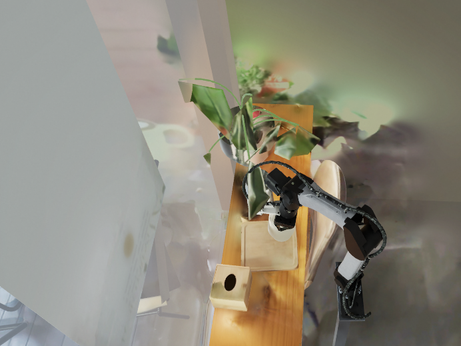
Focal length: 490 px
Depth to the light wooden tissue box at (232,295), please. approx. 157 cm
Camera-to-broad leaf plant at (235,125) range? approx. 158 cm
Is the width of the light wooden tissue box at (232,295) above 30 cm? no
